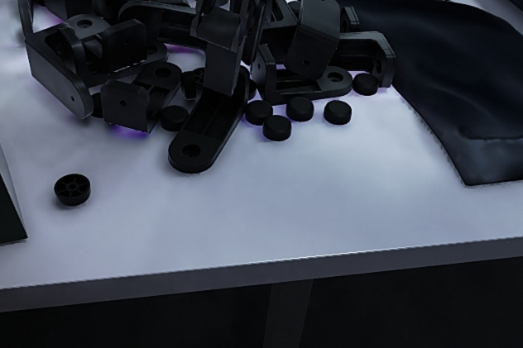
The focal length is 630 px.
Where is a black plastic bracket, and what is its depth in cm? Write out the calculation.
Pixel: (219, 122)
Opposite edges: (181, 171), (244, 66)
Size in the image = √((244 - 181)² + (171 - 66)²) = 122 px
Real size ≈ 9.5 cm
Distance = focal length · real size / size in the image = 630 · 9.5 / 122 = 49.1 cm
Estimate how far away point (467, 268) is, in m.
1.335
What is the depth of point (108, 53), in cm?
48.5
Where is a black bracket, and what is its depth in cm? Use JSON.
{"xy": [59, 73], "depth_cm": 46.6}
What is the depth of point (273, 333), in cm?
102.5
